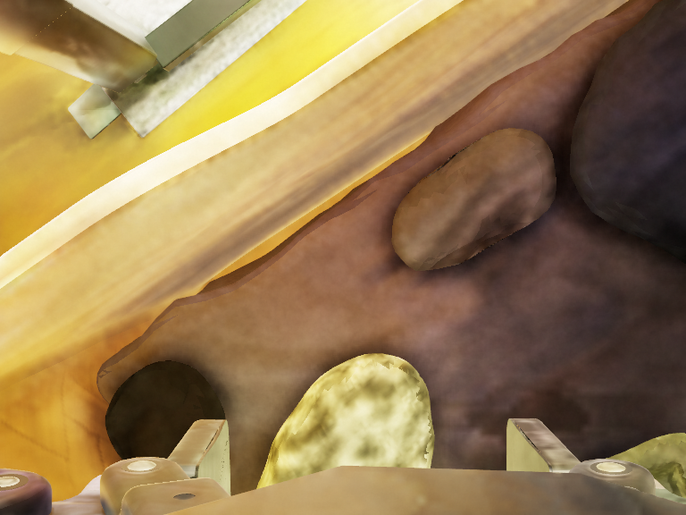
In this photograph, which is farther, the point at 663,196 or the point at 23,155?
the point at 23,155

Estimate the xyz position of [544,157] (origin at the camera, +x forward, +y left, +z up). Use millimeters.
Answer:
(224, -55, 27)

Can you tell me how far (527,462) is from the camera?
0.146 metres

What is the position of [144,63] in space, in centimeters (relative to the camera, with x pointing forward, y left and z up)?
(142.6, 34.8, 34.1)

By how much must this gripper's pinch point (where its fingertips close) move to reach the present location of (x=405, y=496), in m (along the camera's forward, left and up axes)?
(-0.137, 0.002, 0.033)

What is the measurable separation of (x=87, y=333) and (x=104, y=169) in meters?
1.367

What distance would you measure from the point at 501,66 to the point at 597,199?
9.7 cm

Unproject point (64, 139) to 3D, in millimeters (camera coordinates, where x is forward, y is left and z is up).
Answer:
(1550, 530, 226)

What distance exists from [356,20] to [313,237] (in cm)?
133.1

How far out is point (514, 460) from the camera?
0.518 ft

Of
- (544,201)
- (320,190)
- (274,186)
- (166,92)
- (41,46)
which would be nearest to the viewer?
(274,186)

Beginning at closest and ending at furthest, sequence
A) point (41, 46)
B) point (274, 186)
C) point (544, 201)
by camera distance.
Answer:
point (274, 186)
point (544, 201)
point (41, 46)

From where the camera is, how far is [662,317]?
0.235m

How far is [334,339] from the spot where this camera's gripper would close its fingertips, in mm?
70

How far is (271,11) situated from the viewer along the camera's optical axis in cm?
149.7

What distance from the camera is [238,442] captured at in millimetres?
246

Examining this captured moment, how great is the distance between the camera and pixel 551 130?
23.1 centimetres

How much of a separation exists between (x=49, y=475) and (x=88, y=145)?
4.646 feet

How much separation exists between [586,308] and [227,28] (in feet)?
4.503

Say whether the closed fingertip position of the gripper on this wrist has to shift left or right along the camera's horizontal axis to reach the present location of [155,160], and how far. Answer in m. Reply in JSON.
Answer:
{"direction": "left", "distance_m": 0.031}

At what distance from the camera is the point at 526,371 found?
0.241 m

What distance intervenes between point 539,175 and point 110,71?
125.3cm

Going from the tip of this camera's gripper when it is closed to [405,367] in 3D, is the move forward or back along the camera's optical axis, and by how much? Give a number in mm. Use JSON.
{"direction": "forward", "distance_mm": 53}

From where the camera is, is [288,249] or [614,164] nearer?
[614,164]

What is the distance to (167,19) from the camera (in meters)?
1.510

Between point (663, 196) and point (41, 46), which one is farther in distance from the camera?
point (41, 46)

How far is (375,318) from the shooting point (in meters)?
0.237
